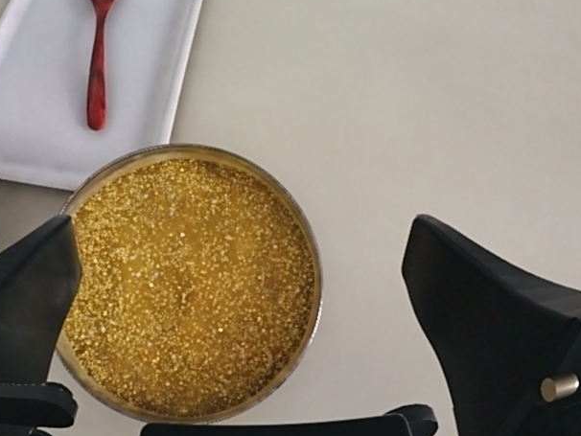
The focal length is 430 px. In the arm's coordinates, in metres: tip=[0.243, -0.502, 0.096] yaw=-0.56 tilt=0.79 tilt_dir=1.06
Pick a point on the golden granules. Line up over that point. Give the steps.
Golden granules: at (192, 284)
Where the gripper would land: (247, 281)
Offset right in the picture ≈ -0.029 m
Offset up in the picture ≈ -0.002 m
Picture right, in the arm's axes = (cos(yaw), sin(yaw)) = (cos(-0.56), sin(-0.56)) = (0.847, -0.531)
Picture up, in the arm's axes = (-sin(yaw), cos(yaw)) = (0.531, 0.847)
Move = offset right × picture right + offset up × picture up = -0.029 × (0.847, -0.531) + (-0.002) × (0.531, 0.847) = (-0.026, 0.014) m
Goal = tip + move = (0.243, -0.502) + (-0.026, 0.014) = (0.217, -0.488) m
Length of the move = √((-0.026)² + 0.014²) = 0.030 m
Already lined up (within 0.02 m)? 0.030 ≥ 0.02, so no
